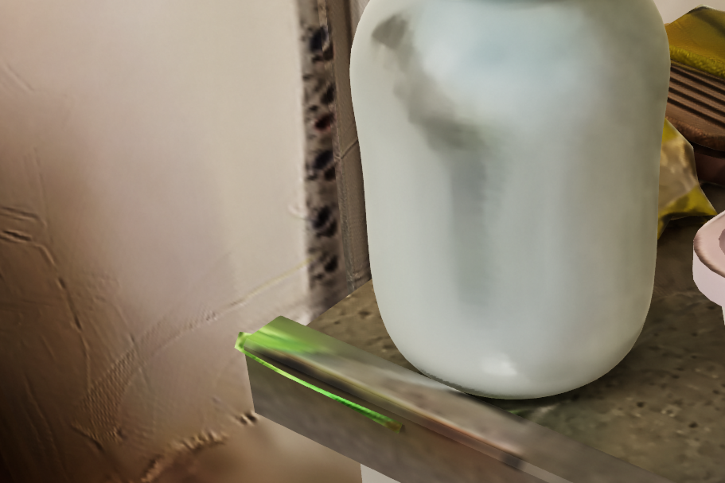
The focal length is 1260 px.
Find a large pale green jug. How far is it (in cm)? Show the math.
Position in the image: (453, 86)
Opposite edges: (359, 144), (661, 144)
Size in pixels = 661 - 359 = 302 px
True size ≈ 13.2 cm
Distance = focal length * true size / size in pixels = 1260 * 13.2 / 302 = 55.1 cm
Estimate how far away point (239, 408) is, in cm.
171.4
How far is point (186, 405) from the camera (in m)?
1.742
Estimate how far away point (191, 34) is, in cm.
138.9
